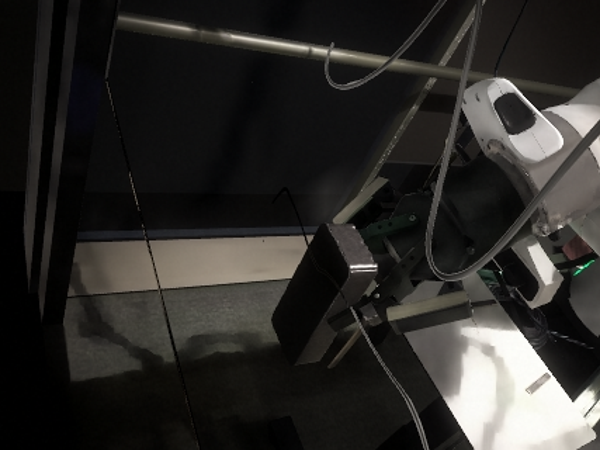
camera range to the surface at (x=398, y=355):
208 cm
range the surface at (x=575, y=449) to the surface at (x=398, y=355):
136 cm
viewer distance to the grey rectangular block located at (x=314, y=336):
45 cm
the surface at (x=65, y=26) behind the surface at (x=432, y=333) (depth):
34 cm
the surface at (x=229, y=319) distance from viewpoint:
191 cm
